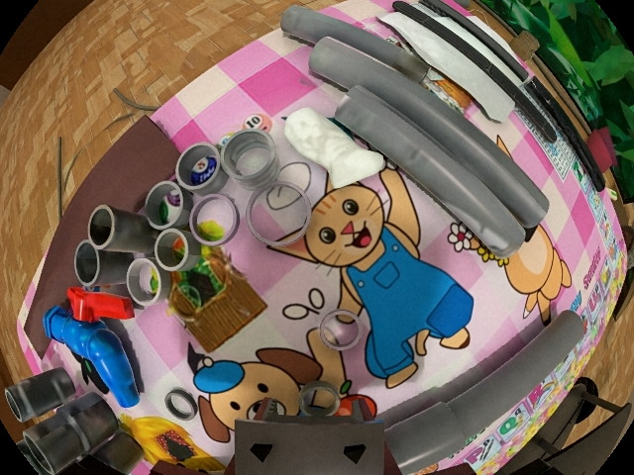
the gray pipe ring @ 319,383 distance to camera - 0.13 m
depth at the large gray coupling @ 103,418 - 0.11 m
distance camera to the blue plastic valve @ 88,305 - 0.12 m
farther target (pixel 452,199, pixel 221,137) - pixel 221,137
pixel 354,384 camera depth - 0.13 m
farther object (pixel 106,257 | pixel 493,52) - pixel 493,52
